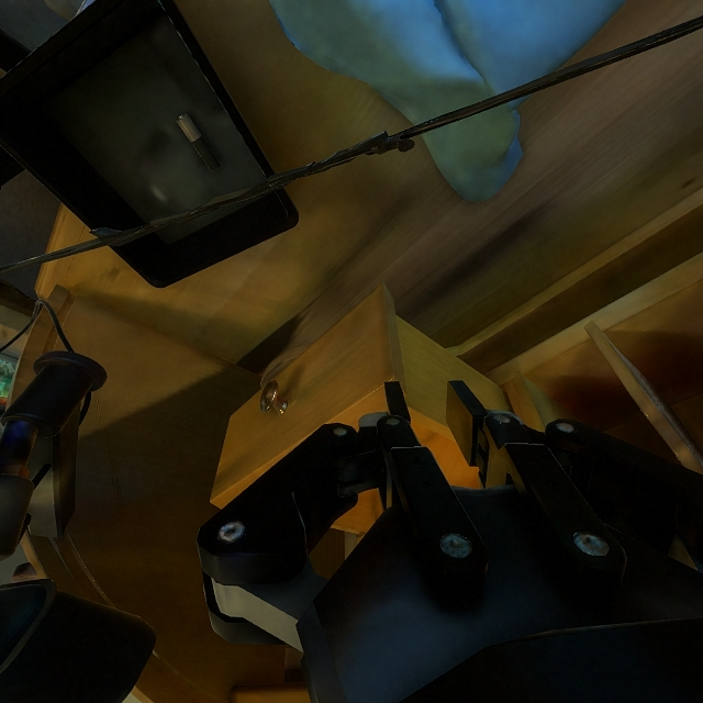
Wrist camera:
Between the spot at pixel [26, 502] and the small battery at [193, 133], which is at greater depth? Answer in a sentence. The small battery at [193, 133] is more distant.
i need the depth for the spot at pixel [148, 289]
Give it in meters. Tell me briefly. Roughly 0.428 meters from the viewpoint.
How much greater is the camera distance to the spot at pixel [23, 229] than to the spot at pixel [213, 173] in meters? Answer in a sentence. The gap is 0.863 meters.
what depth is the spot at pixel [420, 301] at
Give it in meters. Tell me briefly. Estimated at 0.455 meters.
